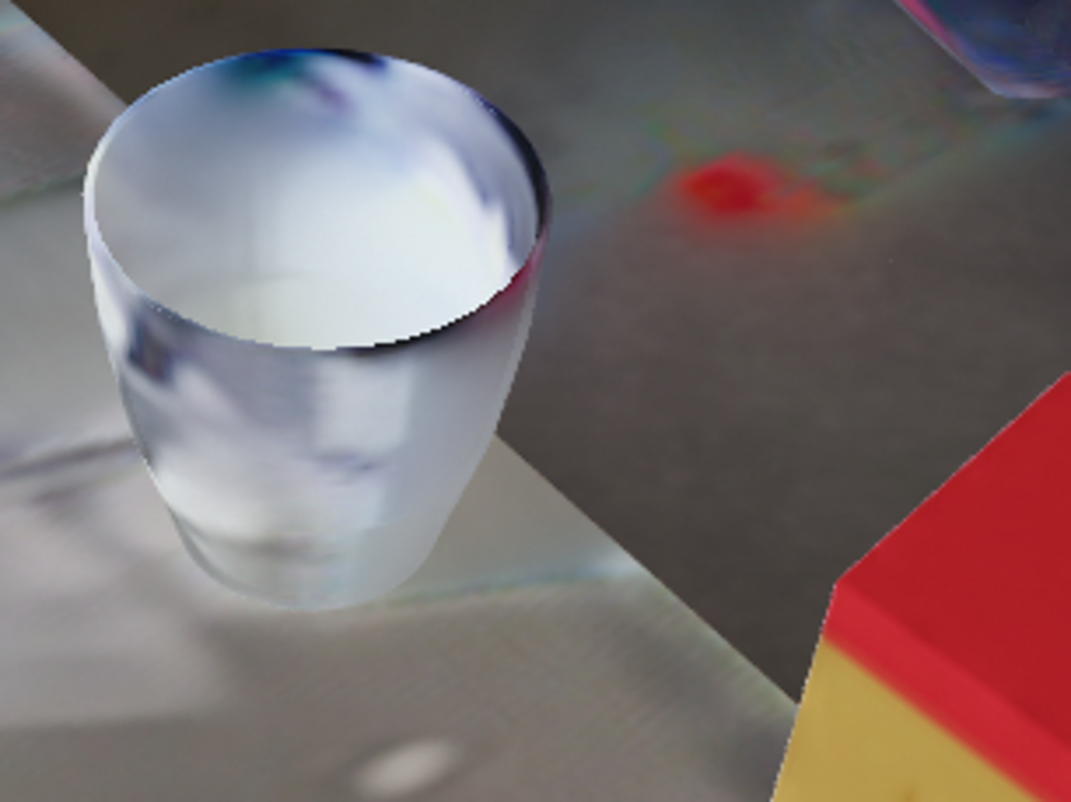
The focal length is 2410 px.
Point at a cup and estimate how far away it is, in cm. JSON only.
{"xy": [393, 327], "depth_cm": 57.7}
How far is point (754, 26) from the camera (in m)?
2.05
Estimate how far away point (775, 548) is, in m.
1.67
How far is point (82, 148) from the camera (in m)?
0.66
